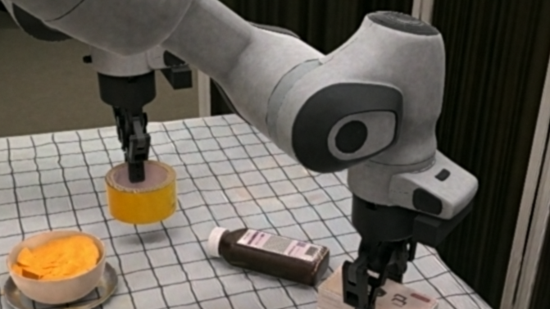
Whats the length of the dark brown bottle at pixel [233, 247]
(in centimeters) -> 15.4 centimeters
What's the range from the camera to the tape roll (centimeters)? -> 108.7 centimeters
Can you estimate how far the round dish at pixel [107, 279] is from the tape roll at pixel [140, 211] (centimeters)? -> 10.3 centimeters
